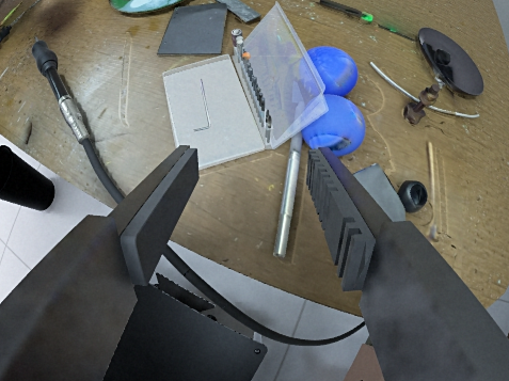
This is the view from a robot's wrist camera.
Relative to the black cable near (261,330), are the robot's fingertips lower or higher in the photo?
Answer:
In the photo, the robot's fingertips appear higher than the black cable near (261,330).
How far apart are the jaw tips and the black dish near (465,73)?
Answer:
My estimate: 29 cm.
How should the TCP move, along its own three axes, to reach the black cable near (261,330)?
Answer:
0 cm right, 15 cm down and 5 cm forward to reach the black cable near (261,330).
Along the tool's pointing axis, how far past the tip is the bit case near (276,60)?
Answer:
About 13 cm along the axis.
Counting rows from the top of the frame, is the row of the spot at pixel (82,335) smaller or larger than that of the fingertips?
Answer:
The row number is larger for the spot at pixel (82,335).
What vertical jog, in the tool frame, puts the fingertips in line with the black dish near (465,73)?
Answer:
For the arm to point straight at the black dish near (465,73), its up/down shift in the gripper's frame is 4 cm up.
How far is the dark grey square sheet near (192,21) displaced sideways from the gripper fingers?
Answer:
7 cm left to line up with the dark grey square sheet.
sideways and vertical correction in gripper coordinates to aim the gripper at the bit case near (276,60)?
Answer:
In the gripper's own frame, pointing the fingers straight at the bit case near (276,60) calls for a shift of 1 cm right and 4 cm up.
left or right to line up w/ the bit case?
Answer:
I'd say right.
